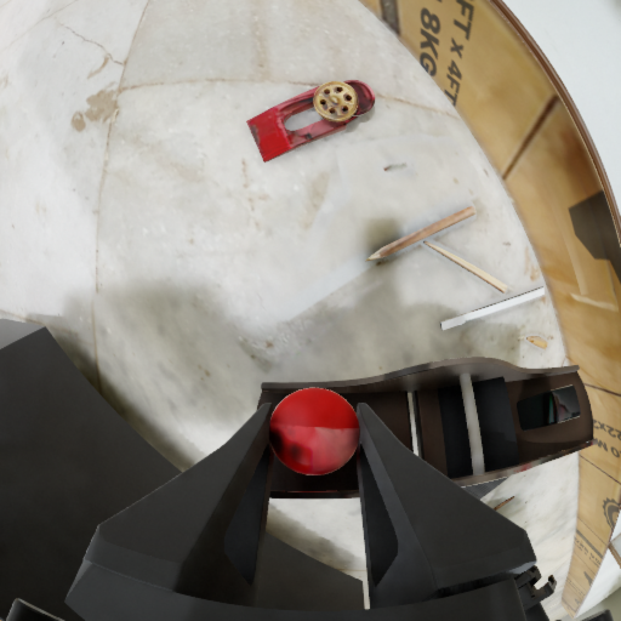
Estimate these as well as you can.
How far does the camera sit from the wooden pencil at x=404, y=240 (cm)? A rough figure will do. Depth: 21 cm.
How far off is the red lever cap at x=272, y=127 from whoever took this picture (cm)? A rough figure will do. That's 20 cm.
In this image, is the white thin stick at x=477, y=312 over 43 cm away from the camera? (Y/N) N
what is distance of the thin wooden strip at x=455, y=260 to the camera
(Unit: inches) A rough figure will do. Looks like 9 in.
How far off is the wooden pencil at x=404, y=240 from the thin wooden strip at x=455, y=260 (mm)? roughly 46 mm
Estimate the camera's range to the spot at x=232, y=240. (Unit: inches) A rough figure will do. I'd estimate 9 in.
